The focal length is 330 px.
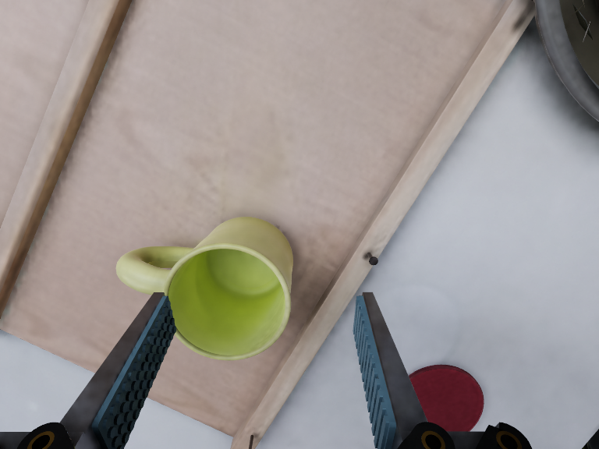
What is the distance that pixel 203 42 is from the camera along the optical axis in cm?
25.8

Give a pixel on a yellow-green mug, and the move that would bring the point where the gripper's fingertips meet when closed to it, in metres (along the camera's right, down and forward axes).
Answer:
(253, 284), offset (-0.025, 0.018, 0.128)

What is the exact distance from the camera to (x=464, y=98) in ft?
0.827

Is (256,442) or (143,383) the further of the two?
(256,442)

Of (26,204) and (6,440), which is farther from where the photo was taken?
(26,204)

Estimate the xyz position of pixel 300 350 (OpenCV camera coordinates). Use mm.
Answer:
(1, 114, 299)

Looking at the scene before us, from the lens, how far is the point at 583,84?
0.229 m

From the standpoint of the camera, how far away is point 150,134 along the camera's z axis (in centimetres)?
27.2

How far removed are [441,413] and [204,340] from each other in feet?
0.860

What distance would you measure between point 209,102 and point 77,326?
0.241m

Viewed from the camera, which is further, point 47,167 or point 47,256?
point 47,256

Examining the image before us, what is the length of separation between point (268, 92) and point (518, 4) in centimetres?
19.2

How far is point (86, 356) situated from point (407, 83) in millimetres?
381

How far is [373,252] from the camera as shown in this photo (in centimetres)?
27.9

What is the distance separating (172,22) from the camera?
0.255m

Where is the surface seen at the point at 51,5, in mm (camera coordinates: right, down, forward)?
(-190, -168, 252)

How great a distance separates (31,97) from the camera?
266mm

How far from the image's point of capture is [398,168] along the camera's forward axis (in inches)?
10.98
